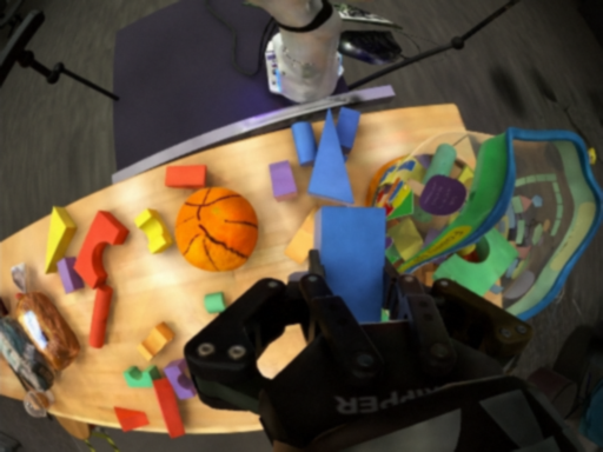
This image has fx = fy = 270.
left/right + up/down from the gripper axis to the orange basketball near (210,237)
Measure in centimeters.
The in-plane displacement from the gripper axis to the orange basketball near (210,237) amounts to 15.3 centimeters left and 4.9 centimeters down.
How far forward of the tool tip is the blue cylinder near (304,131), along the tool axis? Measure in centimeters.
Close to 31.3 centimeters.
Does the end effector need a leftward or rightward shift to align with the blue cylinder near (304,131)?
The blue cylinder near (304,131)? left.
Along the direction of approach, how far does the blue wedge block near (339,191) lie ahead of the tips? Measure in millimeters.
239 millimeters more.
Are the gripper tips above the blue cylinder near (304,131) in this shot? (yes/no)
No.
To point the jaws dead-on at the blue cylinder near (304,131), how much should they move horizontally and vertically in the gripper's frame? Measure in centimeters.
The sideways and vertical offset from the gripper's axis to the blue cylinder near (304,131) is 1.9 centimeters left and 9.6 centimeters up.
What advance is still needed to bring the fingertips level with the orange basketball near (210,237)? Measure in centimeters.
That'd be 18.2 centimeters.
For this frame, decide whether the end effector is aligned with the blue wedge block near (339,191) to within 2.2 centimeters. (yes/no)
no
